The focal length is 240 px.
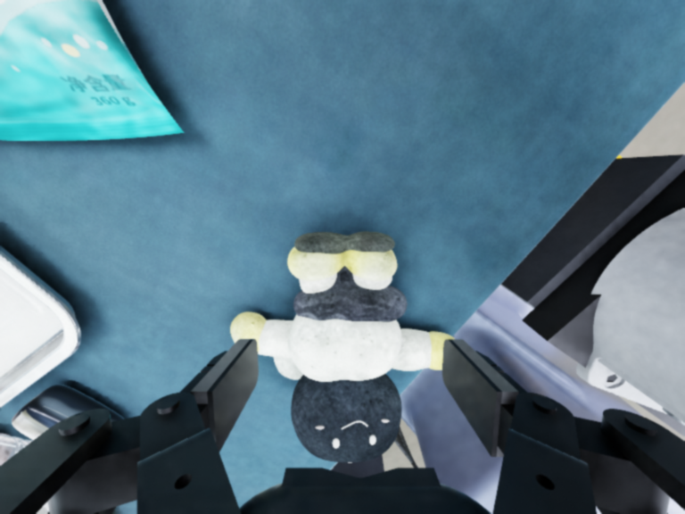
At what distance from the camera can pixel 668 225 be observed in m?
0.15

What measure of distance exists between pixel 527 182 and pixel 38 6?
28.2 cm

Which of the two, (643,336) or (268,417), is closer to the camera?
(643,336)

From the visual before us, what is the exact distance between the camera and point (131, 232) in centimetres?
18.2

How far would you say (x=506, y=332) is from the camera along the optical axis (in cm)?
35.9

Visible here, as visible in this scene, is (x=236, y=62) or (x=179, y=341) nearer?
(x=236, y=62)

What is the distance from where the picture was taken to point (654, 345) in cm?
14.7

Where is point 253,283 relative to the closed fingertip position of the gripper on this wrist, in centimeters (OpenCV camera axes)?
(-7.7, -2.4, 8.0)

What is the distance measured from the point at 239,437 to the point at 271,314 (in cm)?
16.1

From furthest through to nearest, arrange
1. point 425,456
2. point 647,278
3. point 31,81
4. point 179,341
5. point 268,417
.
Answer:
point 425,456
point 268,417
point 179,341
point 647,278
point 31,81

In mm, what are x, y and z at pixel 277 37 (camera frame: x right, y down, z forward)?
(-39, -131, 142)

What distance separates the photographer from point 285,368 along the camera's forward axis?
20.1 centimetres

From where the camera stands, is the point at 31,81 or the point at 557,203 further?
the point at 557,203

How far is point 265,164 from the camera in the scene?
0.17 meters

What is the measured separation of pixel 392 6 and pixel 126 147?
192 millimetres

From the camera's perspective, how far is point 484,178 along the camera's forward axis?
0.17 meters

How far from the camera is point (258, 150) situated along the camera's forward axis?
0.16 metres

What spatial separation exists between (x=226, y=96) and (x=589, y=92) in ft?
0.76

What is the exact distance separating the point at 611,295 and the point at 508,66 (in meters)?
0.17

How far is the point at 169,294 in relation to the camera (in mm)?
199

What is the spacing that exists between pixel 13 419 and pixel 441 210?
39.4 centimetres

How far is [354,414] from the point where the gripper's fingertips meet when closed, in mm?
78

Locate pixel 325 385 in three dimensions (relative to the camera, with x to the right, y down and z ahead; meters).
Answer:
(-0.012, 0.095, 0.177)

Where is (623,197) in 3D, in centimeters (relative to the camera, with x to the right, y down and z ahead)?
(21.6, -4.6, 18.3)

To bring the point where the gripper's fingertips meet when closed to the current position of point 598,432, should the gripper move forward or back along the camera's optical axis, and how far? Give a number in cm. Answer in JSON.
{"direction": "back", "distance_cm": 5.4}

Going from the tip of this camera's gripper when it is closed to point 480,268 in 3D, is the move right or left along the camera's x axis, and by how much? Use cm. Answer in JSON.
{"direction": "right", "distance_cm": 10.7}

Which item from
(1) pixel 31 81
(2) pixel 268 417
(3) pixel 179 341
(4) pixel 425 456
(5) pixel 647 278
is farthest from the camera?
(4) pixel 425 456
